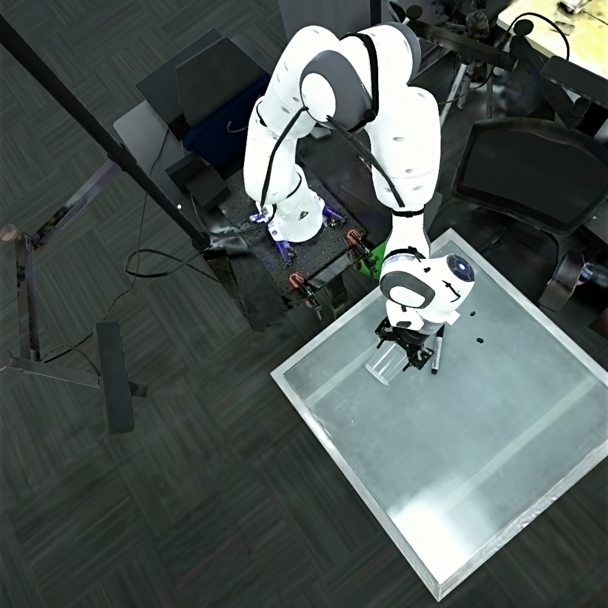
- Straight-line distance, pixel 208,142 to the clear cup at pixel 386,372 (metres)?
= 0.87
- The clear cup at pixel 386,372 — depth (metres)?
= 1.03
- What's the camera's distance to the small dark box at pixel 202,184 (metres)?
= 1.35
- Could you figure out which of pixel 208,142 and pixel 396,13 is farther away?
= pixel 208,142
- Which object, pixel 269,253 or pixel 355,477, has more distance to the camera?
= pixel 269,253
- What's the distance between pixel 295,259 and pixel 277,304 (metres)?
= 0.15
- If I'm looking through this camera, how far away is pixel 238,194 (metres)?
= 1.36
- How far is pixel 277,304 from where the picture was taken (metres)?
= 1.23
